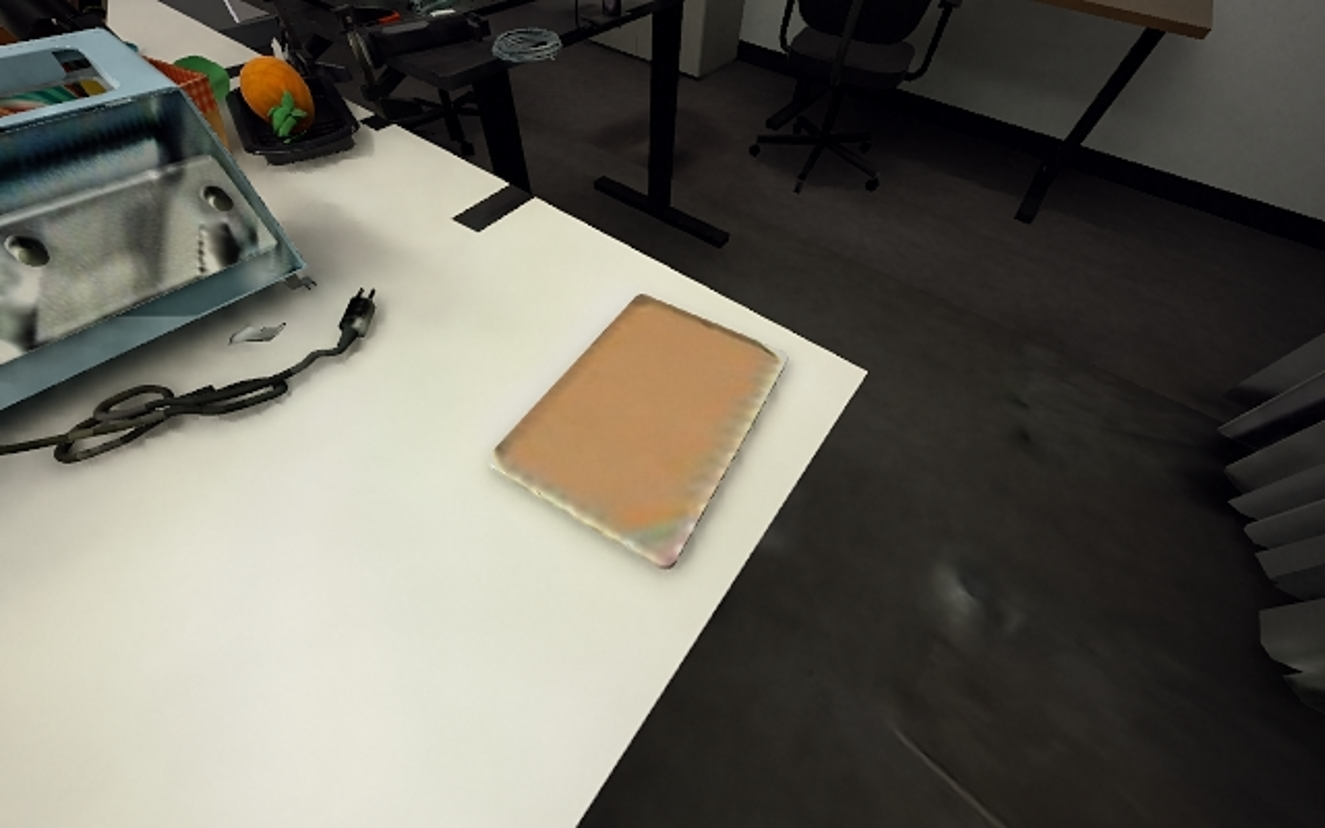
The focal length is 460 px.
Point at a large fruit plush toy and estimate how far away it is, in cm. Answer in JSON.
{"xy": [266, 87], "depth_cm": 64.2}
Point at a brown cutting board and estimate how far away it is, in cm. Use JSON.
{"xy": [661, 454], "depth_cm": 42.0}
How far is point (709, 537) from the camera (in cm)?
39.2
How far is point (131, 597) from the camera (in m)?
0.342
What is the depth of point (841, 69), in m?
1.753
